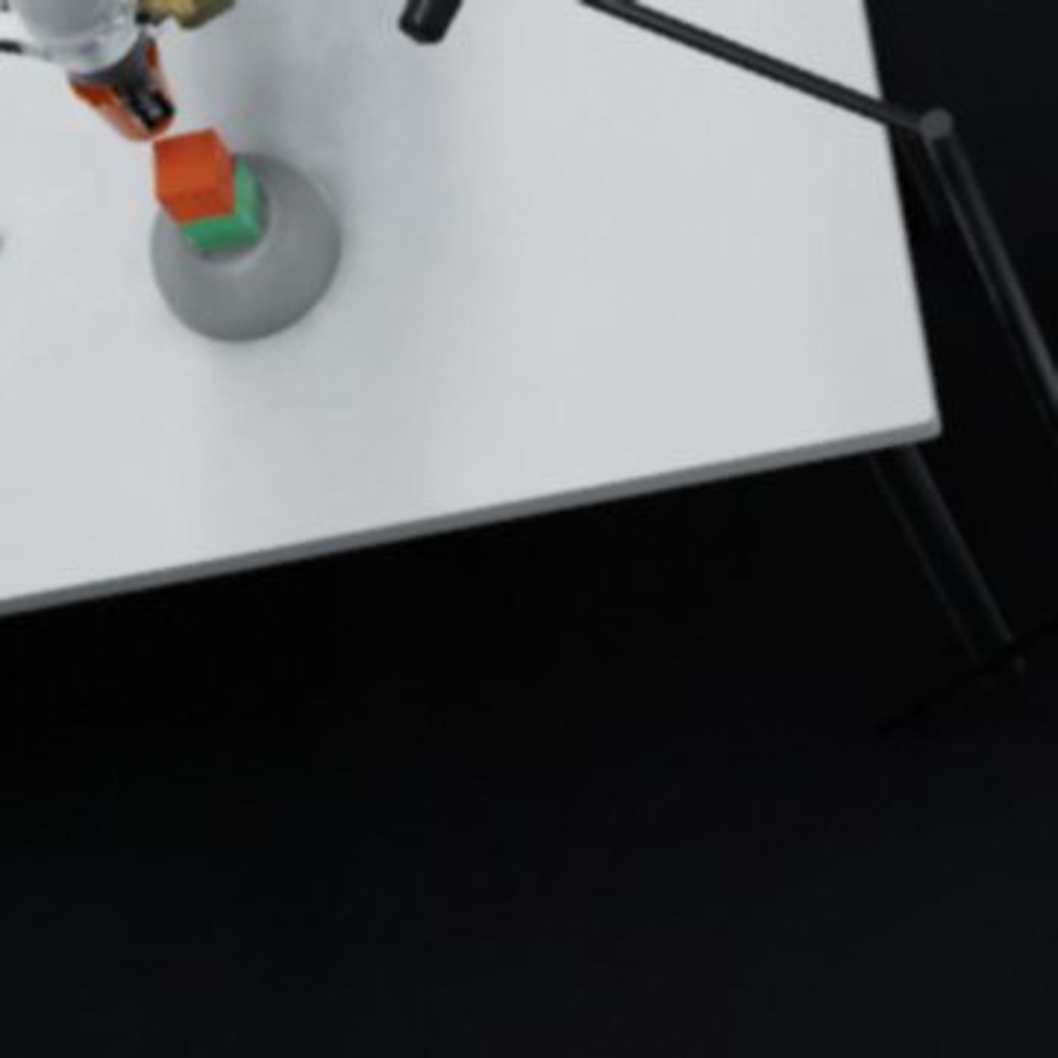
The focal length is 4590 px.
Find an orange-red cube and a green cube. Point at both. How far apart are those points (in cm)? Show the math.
Orange-red cube: at (186, 171), depth ≈ 384.5 cm
Green cube: at (248, 221), depth ≈ 389.8 cm
Offset across the image ≈ 6.6 cm
Depth offset = 389.8 - 384.5 = 5.3 cm
Straight-line distance = √(offset across the image² + depth offset²) = √(6.6² + 5.3²) = 8.5 cm
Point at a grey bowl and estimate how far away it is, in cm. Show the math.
Position in the image: (204, 286)
Edges: (169, 308), (325, 191)
Size in the image = √((325 - 169)² + (308 - 191)²) = 195 px
Real size ≈ 16.9 cm
Distance from the camera = focal length · real size / size in the image = 4590 · 16.9 / 195 = 397.8 cm
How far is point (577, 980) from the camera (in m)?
4.45
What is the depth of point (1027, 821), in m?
4.35
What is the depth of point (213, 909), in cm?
460.8
